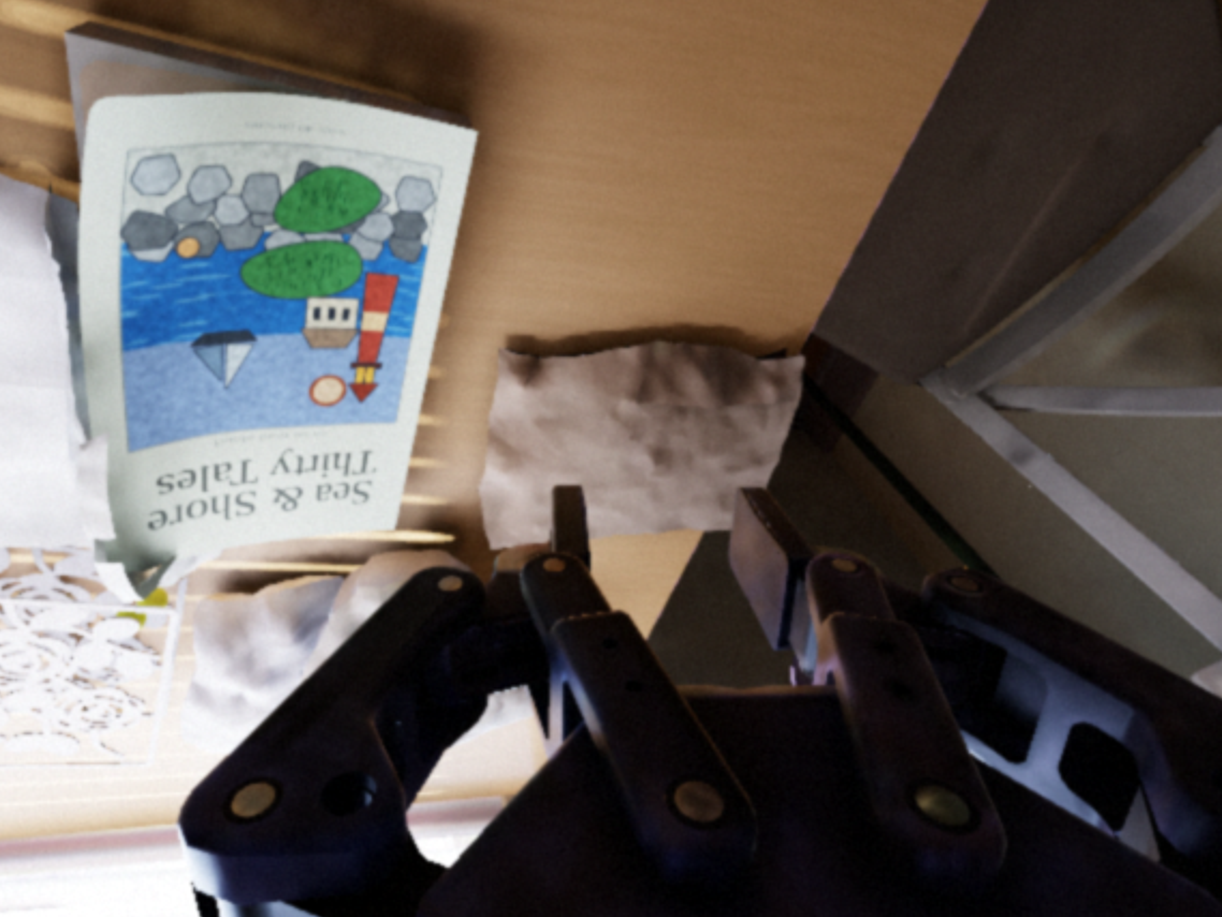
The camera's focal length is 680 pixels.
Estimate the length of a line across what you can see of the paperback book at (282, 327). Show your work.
Physical size ≈ 19.6 cm
Edge pixels: (269, 66), (294, 538)
Size in pixels = √((294 − 269)² + (538 − 66)²) = 473 px
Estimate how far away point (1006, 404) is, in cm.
68.1
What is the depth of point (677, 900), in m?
0.067
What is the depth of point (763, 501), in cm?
15.5
